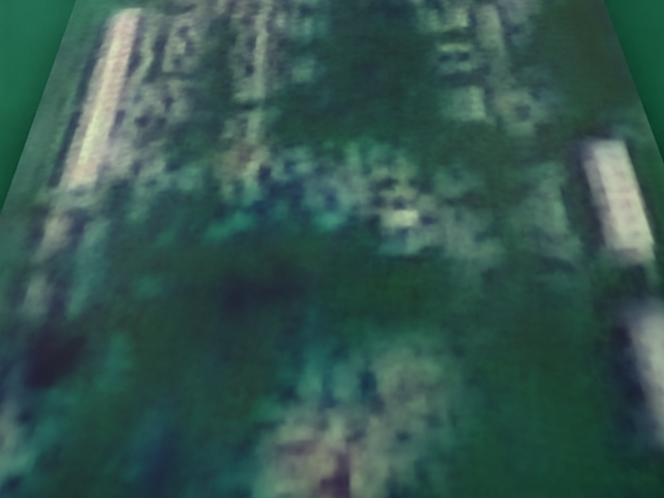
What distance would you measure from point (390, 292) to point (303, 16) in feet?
0.211

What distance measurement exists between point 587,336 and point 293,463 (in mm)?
39

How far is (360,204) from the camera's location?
114 mm

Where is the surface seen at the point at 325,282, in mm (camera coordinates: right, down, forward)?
(-1, 5, 106)

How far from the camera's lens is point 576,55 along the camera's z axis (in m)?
0.131

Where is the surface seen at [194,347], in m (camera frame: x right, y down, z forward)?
(-0.018, 0.013, 0.101)

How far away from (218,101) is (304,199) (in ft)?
0.091

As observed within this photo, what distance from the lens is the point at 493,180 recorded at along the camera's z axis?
0.378 feet

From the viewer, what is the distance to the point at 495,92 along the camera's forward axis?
12.7 cm

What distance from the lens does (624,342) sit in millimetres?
97

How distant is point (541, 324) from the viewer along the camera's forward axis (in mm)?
99

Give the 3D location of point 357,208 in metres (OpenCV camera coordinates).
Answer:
(0.004, -0.006, 0.114)

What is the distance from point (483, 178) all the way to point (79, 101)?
0.070 m

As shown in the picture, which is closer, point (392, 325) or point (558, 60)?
point (392, 325)

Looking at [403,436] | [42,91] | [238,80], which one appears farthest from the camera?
[42,91]

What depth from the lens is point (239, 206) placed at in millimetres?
116

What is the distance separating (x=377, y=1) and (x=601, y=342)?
0.079 metres

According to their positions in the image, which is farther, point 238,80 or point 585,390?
point 238,80

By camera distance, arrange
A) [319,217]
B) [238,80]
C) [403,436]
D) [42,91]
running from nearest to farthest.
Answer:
[403,436] < [319,217] < [238,80] < [42,91]

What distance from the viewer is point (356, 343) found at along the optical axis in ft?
0.327

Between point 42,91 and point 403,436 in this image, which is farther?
point 42,91

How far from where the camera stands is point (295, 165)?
12.0 centimetres

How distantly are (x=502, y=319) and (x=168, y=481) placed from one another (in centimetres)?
4.5
